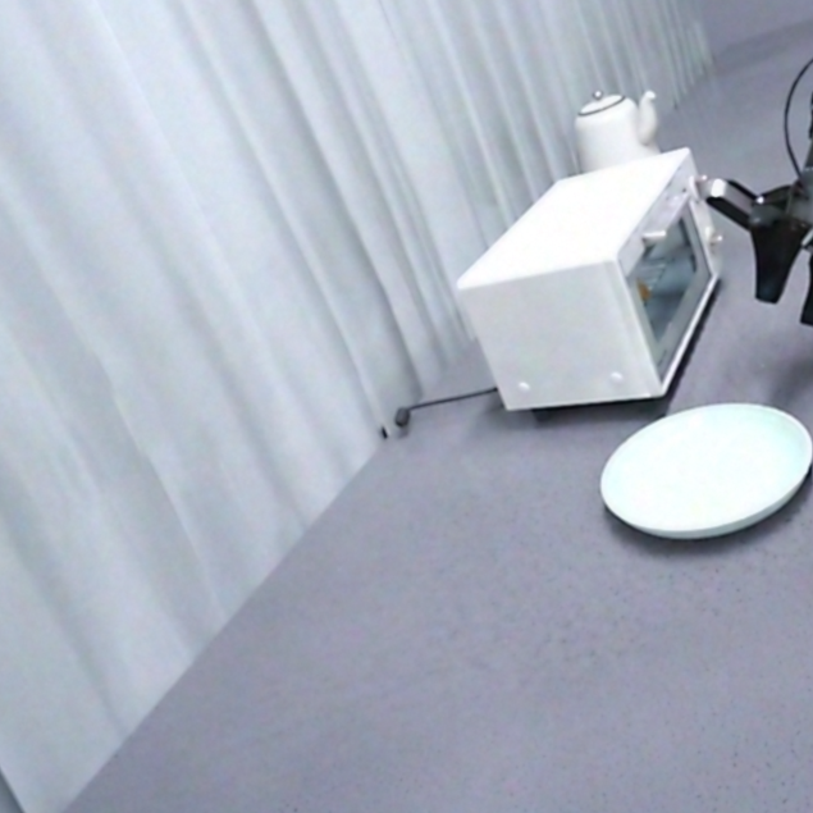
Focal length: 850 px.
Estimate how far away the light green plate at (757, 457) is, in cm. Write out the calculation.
Actual size ≈ 19.4 cm
Opposite edges: (604, 497), (811, 445)
Size in the image = √((811 − 604)² + (497 − 445)²) = 213 px
Depth = focal length × actual size / size in the image = 850 × 19.4 / 213 = 77.4 cm
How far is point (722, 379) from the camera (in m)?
0.971
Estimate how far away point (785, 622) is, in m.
0.624
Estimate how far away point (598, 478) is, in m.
0.886
